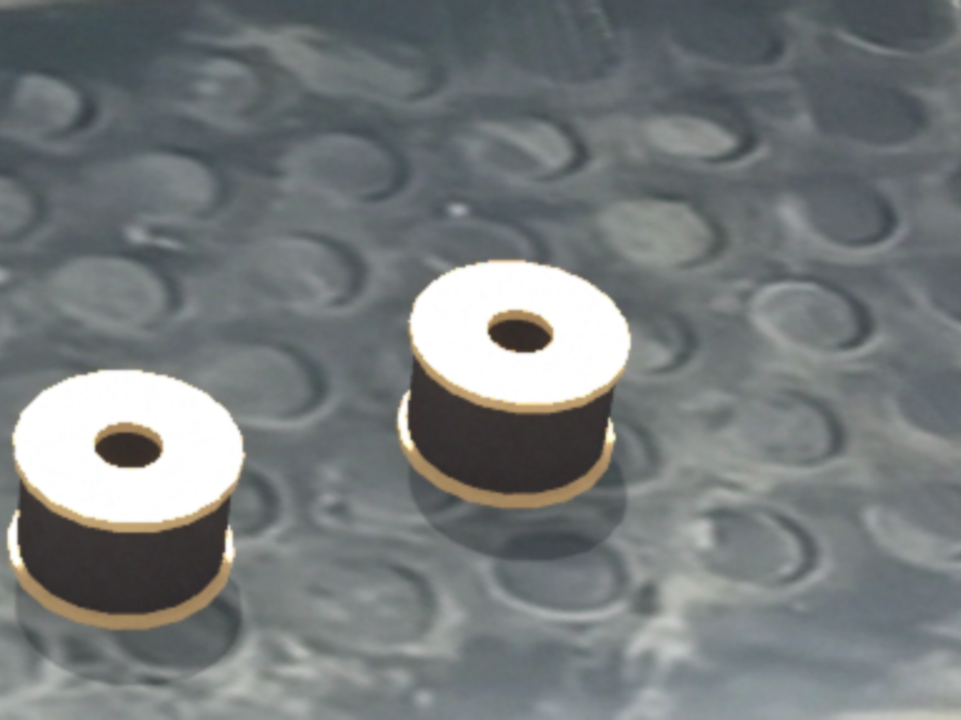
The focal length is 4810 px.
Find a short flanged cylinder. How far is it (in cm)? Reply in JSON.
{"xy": [96, 511], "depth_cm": 53.3}
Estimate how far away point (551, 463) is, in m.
0.56
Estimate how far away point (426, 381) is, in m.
0.56
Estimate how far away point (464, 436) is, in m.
0.56
